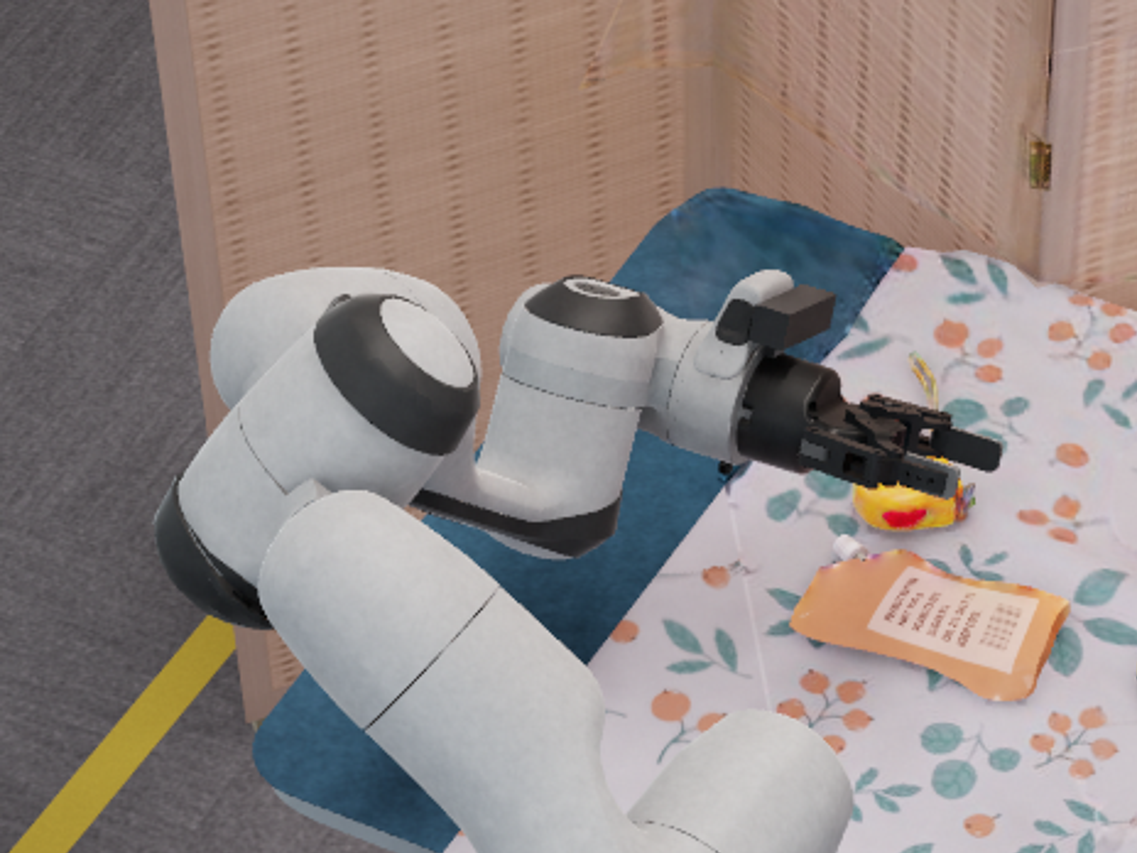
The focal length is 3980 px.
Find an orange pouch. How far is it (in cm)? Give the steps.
Location: (1001, 650)
Opposite edges: (813, 577), (1048, 655)
Span in pixels = sqrt((1048 - 813)^2 + (655 - 577)^2) = 248 px
Real span ≈ 18.5 cm
Depth = focal length * real span / span in pixels = 3980 * 18.5 / 248 = 296.9 cm
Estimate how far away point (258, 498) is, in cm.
222.5
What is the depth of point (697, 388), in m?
2.657
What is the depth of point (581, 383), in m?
2.590
